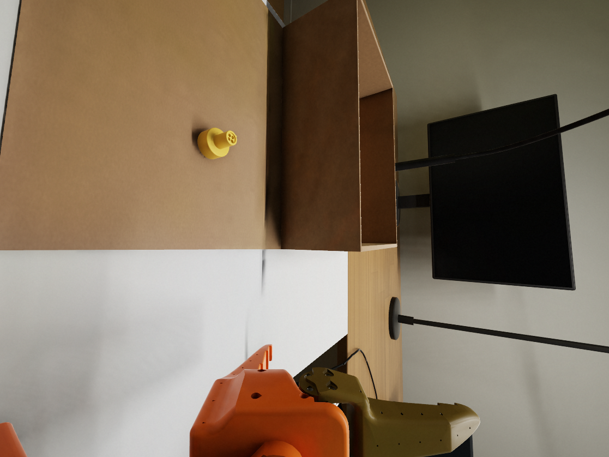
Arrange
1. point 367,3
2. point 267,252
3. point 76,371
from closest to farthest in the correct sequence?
point 76,371, point 267,252, point 367,3

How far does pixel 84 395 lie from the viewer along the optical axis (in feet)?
0.433

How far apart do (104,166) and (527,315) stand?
1.274 m

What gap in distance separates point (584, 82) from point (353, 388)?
4.552ft

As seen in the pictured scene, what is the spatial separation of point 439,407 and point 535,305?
111.7 cm

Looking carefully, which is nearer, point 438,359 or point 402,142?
point 438,359

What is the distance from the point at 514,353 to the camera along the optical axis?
3.090 ft

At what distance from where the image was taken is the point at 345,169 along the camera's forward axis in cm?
26.3

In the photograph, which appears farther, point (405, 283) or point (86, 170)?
point (405, 283)

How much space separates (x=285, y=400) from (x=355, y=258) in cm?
47.7

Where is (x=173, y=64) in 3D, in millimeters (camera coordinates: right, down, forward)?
(-107, -133, 179)

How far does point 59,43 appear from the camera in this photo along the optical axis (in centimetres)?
12.0

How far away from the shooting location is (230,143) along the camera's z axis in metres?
0.191

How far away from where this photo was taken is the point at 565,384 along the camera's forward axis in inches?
34.50

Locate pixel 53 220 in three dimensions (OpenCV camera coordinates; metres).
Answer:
(-0.139, -0.005, 0.119)

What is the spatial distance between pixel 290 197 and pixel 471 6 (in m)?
1.461

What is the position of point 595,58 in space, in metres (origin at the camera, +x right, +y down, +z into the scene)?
(1.019, -0.608, 0.895)

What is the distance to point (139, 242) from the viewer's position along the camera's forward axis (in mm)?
157

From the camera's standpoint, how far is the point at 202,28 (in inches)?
8.00

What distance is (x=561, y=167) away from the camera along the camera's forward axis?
2.498 feet

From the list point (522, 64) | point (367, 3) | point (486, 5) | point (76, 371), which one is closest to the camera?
point (76, 371)

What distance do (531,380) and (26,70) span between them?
1.387 meters

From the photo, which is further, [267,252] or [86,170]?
[267,252]
